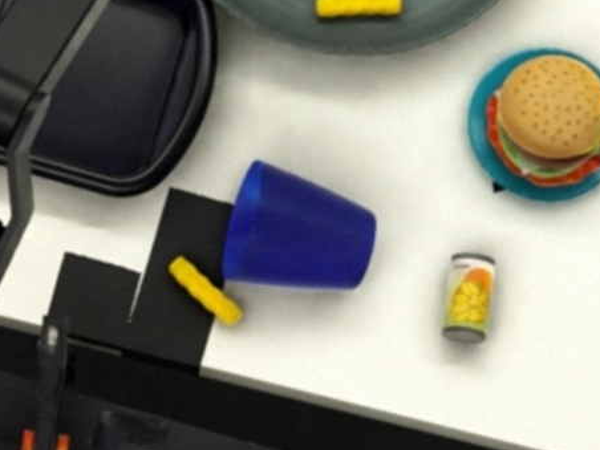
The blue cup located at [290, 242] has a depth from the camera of 2.73 m.
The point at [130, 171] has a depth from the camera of 2.80 m.
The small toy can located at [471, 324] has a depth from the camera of 2.76 m.
